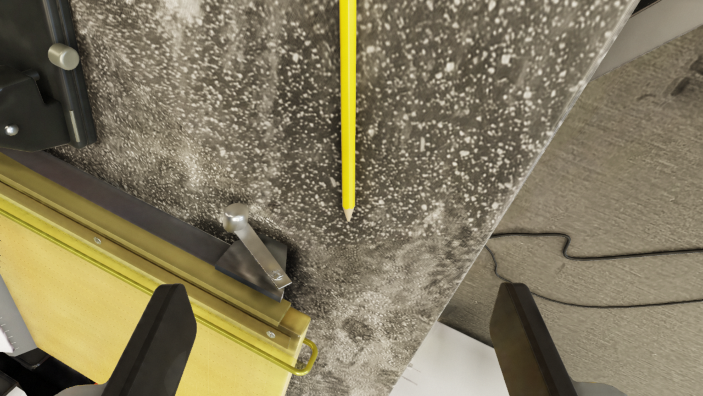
Which has the larger depth value, the spot at pixel (428, 246) or the spot at pixel (132, 322)?
the spot at pixel (132, 322)
Which has the larger depth value, the spot at pixel (412, 264) or the black power cord at (566, 246)?
the black power cord at (566, 246)
Which has the larger depth value, the yellow pencil at (346, 8) or the spot at pixel (267, 161)?
the spot at pixel (267, 161)
